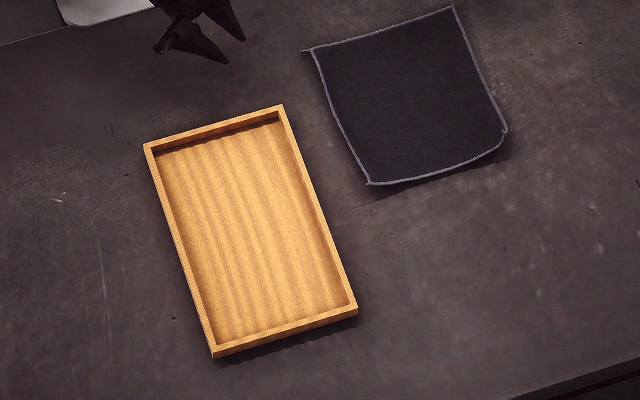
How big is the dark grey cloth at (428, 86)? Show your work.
True size ~ 22.2 cm
Opposite edges: (339, 127), (477, 65)
Apparent size = sqrt((477 - 339)**2 + (127 - 65)**2) = 151 px
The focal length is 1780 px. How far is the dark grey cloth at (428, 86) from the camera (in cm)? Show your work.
Distance from the camera = focal length * true size / apparent size = 1780 * 22.2 / 151 = 261.7 cm
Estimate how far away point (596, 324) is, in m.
2.353
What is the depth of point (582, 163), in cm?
245.5
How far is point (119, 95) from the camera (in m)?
2.487
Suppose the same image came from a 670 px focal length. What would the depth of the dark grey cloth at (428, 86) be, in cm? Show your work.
Distance from the camera = focal length * true size / apparent size = 670 * 22.2 / 151 = 98.5 cm
